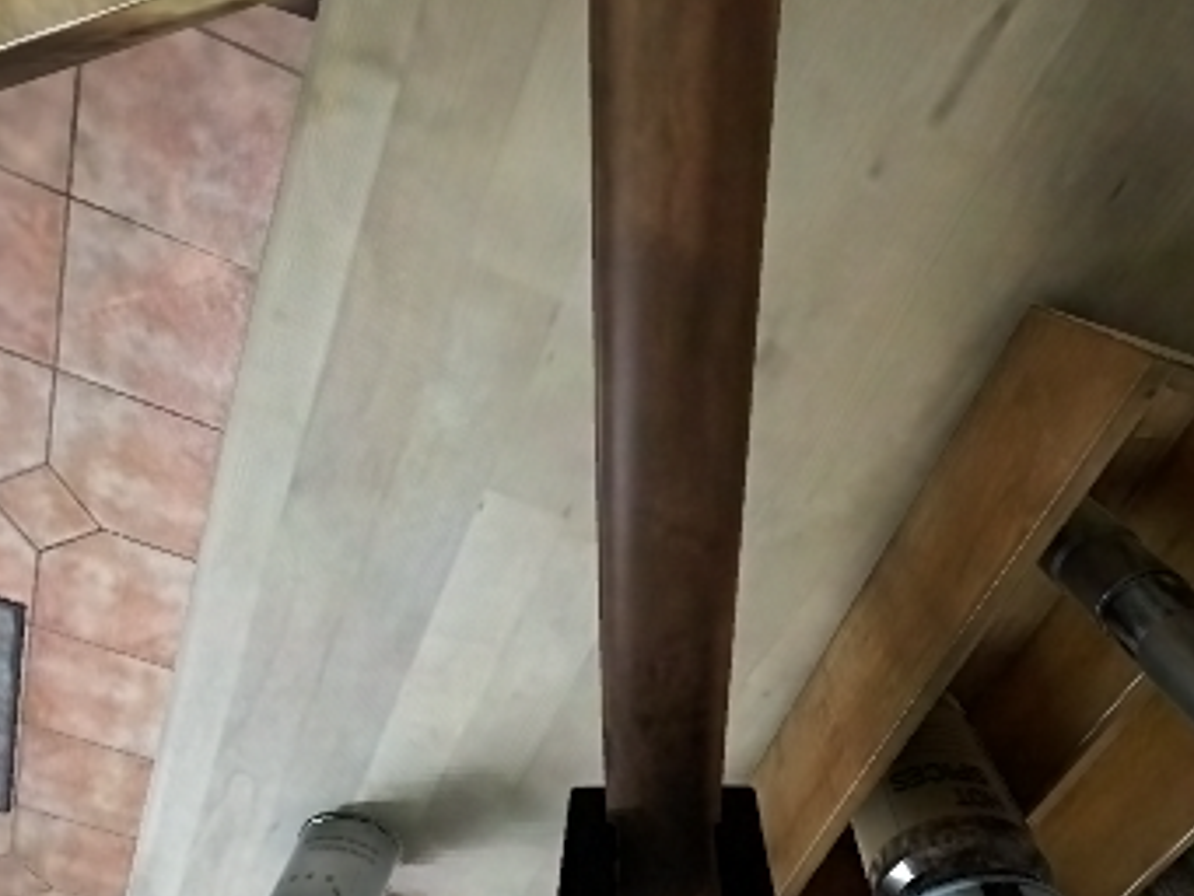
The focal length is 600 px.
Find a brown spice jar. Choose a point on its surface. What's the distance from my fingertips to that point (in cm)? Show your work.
Where the fingertips would meet: pixel (660, 825), depth ≈ 9.4 cm
Brown spice jar: pixel (929, 806), depth ≈ 19.7 cm
Forward = object depth − fingertip depth = 19.7 − 9.4 = 10.3 cm
Right of the fingertips ≈ 9.2 cm
Down from the fingertips ≈ 6.8 cm
Total distance = √(forward² + right² + down²) = √(10.3² + 9.2² + 6.8²) = 15.4 cm
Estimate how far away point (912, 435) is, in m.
0.216
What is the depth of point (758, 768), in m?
0.277
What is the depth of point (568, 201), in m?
0.188
